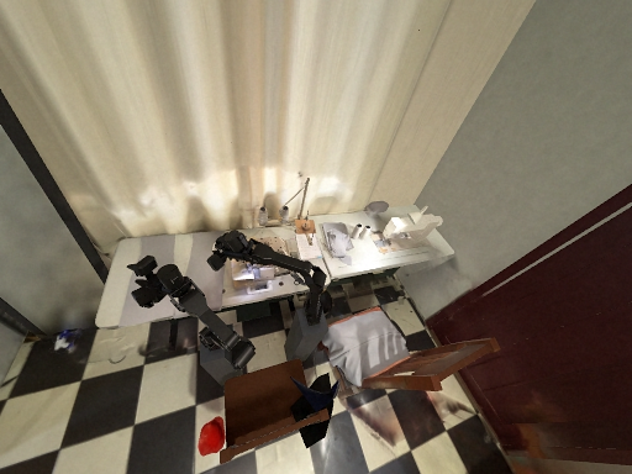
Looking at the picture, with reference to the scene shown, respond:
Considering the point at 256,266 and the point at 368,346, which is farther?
the point at 368,346

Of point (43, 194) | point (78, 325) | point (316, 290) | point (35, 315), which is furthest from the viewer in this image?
point (78, 325)

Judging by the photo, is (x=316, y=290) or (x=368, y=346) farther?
(x=368, y=346)

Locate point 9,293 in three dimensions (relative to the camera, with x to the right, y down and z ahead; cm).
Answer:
(-164.2, 30.1, 116.0)

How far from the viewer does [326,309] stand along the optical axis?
72.29 inches

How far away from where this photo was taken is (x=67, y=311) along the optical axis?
53.86 inches

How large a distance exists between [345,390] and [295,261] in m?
1.149

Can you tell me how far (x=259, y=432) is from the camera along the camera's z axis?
102.8 centimetres

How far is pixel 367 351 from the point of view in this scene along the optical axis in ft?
4.200

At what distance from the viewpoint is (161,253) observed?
3.934 feet

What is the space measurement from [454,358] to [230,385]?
1.070 m

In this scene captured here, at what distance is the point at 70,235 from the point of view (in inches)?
43.12

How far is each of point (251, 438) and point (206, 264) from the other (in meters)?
0.867

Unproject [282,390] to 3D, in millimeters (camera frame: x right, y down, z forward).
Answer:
(-180, 817, 1152)

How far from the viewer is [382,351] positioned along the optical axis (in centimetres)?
129.9

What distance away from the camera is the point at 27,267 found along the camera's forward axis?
1.114m

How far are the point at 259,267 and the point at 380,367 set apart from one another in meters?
0.889
